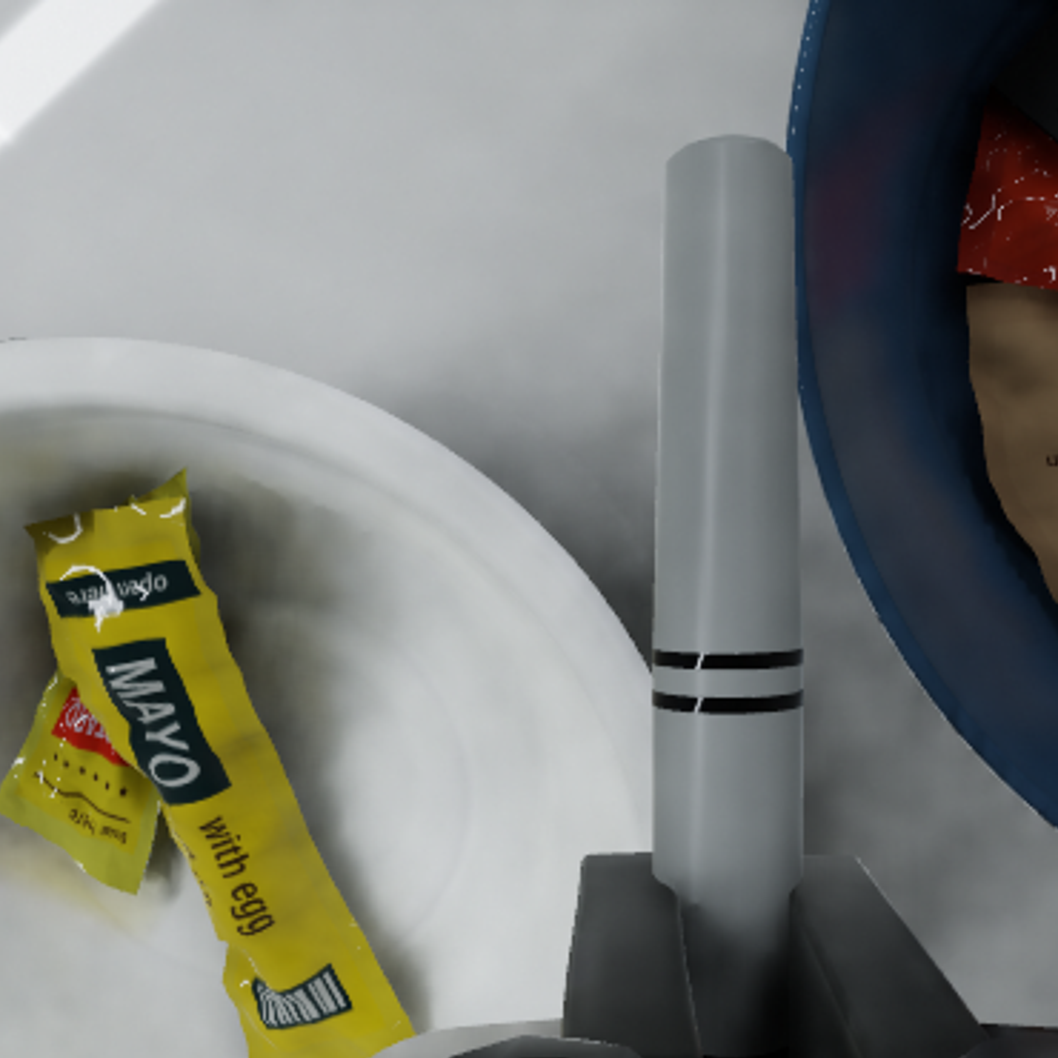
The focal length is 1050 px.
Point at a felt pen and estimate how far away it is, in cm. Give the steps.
Position in the image: (722, 447)
Edge pixels: (651, 639), (803, 639)
Size in pixels = 803 − 651 = 152 px
Actual size ≈ 1.1 cm
Distance from the camera = focal length × actual size ÷ size in pixels = 1050 × 1.1 ÷ 152 = 7.6 cm
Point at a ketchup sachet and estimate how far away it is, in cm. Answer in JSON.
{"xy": [1030, 218], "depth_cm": 16.2}
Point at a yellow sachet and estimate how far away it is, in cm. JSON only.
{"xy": [313, 1013], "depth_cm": 18.0}
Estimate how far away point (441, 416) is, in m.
0.177
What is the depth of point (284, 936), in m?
0.176
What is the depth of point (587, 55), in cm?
16.7
